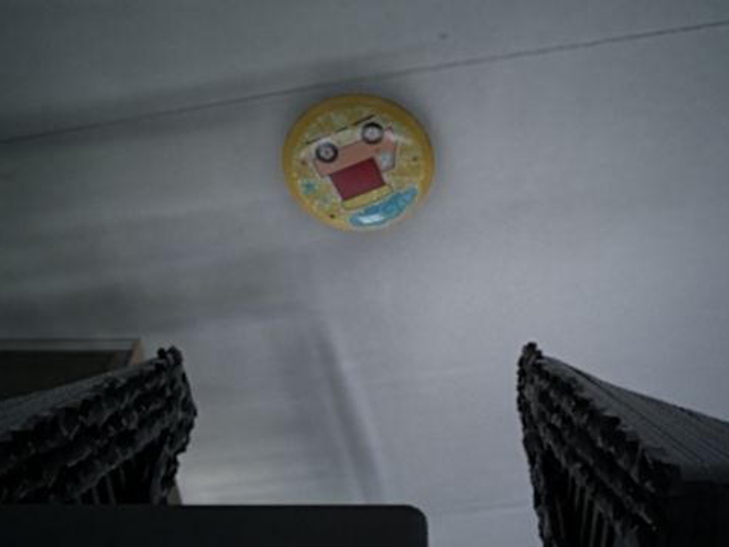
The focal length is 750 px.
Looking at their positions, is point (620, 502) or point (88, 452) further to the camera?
point (88, 452)

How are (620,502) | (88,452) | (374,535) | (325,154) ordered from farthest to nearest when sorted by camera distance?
1. (325,154)
2. (88,452)
3. (620,502)
4. (374,535)

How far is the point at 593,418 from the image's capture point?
0.10m

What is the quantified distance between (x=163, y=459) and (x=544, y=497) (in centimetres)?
6.9

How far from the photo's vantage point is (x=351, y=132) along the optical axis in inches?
7.98

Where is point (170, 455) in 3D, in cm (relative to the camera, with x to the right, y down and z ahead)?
(-3.7, 3.4, 14.4)

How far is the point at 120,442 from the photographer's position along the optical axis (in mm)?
123

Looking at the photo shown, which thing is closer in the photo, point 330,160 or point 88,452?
point 88,452

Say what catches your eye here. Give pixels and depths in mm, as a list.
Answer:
- round yellow cartoon badge [343,154]: 206 mm

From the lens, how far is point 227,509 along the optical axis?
74 mm

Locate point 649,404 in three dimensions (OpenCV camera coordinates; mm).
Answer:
(40, 18, 103)

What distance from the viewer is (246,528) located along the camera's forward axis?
0.07 meters

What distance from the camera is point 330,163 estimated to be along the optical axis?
0.21 m

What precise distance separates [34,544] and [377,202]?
0.510ft

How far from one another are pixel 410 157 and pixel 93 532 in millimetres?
152

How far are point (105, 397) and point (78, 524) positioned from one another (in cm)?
4.8

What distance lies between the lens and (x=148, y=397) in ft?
0.44

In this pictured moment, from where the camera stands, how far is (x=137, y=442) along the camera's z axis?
128 mm
